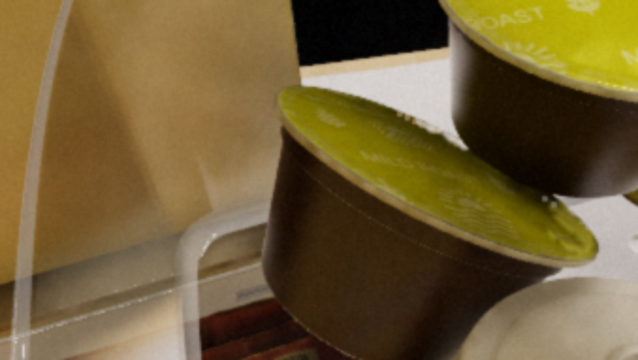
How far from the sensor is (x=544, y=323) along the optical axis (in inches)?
2.80

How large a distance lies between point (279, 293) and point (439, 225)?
31 millimetres

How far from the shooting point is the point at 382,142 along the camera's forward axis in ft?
0.274

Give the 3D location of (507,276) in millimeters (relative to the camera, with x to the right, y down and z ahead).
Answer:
(24, 12, 75)

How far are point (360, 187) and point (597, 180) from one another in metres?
0.043

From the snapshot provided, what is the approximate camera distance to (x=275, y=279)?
0.289 feet

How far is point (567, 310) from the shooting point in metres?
0.072

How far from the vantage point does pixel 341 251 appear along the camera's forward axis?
7.7 centimetres

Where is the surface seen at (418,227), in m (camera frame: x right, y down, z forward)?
(0.012, 0.006, 0.070)

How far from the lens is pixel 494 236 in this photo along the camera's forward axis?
0.069m

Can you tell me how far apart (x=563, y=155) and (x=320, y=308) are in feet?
0.137

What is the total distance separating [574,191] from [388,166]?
36mm

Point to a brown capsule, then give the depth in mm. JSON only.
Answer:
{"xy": [420, 274], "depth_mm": 74}

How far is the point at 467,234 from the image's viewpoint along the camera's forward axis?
0.067 m

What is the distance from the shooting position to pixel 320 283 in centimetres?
8.0
